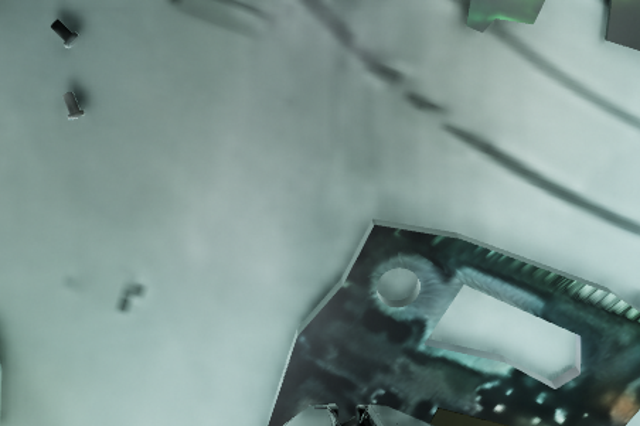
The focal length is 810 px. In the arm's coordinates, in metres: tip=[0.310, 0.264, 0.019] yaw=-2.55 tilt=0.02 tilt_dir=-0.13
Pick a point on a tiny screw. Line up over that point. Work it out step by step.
Tiny screw: pixel (60, 27)
Where the gripper would land: (335, 332)
Gap right in the picture ≈ -0.037 m
Gap up in the picture ≈ 0.044 m
Picture right, in the arm's axes = (cos(yaw), sin(yaw)) = (cos(-2.55), sin(-2.55)) = (-0.830, -0.558)
Picture up, in the arm's axes = (-sin(yaw), cos(yaw)) = (0.558, -0.830)
Move = gap right × picture right + gap up × picture up = -0.037 × (-0.830, -0.558) + 0.044 × (0.558, -0.830) = (0.055, -0.016) m
New position = tip + move = (0.310, 0.264) + (0.055, -0.016) = (0.365, 0.248) m
Length of the move = √(0.055² + (-0.016)²) = 0.057 m
Lined up to begin with (within 0.02 m)? 0.057 ≥ 0.02, so no
